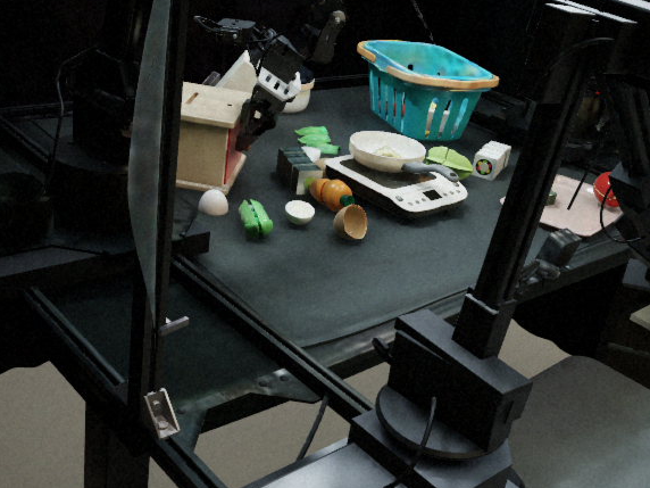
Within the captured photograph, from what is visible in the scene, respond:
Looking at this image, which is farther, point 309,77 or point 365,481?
point 309,77

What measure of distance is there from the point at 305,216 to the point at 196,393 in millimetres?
387

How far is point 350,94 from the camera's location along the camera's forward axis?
1.712m

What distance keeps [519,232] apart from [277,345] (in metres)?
0.334

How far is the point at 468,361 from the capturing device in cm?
58.8

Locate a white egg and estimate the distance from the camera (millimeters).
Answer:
(207, 204), 1099 millimeters

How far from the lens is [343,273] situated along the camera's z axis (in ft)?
3.313

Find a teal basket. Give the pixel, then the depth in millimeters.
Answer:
[461,92], 1461 millimeters

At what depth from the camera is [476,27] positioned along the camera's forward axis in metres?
1.845

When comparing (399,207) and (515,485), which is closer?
(515,485)

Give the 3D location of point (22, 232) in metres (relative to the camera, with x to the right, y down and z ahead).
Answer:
(-0.317, -0.012, 0.872)

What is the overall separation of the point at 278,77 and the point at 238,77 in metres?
0.194

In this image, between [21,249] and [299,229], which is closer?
[21,249]

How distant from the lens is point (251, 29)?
112.8 cm

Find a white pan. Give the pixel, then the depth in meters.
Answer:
[365,143], 1.305 meters

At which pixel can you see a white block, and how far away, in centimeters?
[481,166], 137.4 centimeters

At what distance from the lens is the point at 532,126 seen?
0.536m

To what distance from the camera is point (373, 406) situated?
75.0 cm

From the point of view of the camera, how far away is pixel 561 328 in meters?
1.896

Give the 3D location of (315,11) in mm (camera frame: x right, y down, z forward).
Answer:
(-12, -300, 1075)

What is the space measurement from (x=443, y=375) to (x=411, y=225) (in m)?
0.582
